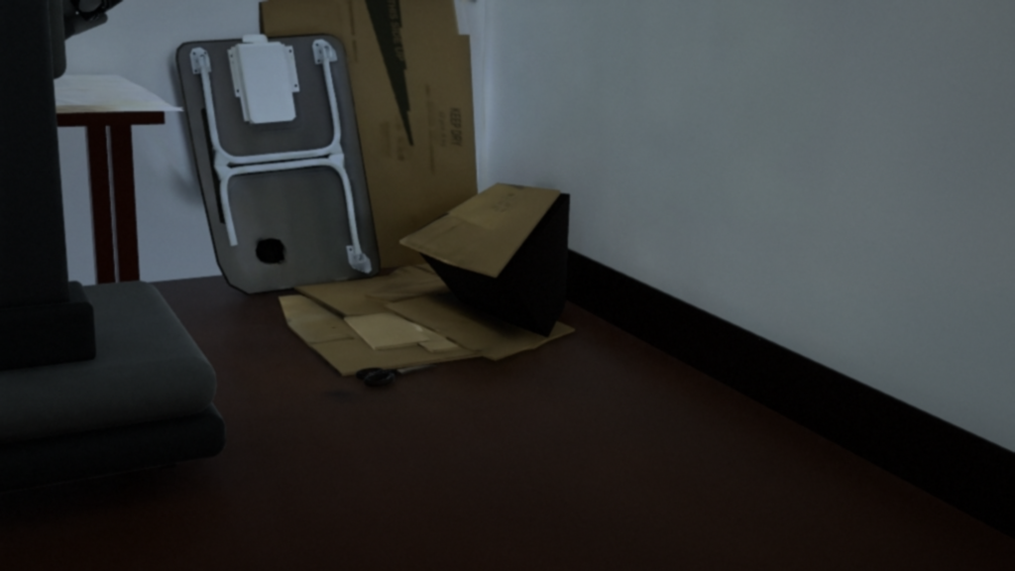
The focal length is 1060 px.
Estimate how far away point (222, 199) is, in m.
2.45
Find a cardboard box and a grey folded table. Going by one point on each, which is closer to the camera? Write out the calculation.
Cardboard box: at (522, 277), depth ≈ 221.3 cm
Grey folded table: at (287, 220), depth ≈ 254.0 cm
Compare the depths: 221.3 < 254.0
Closer to the camera: cardboard box
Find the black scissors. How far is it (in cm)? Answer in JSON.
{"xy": [364, 374], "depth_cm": 201.3}
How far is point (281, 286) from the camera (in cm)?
253.2
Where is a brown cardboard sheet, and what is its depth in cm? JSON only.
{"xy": [437, 314], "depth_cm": 236.4}
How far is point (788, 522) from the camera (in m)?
1.56
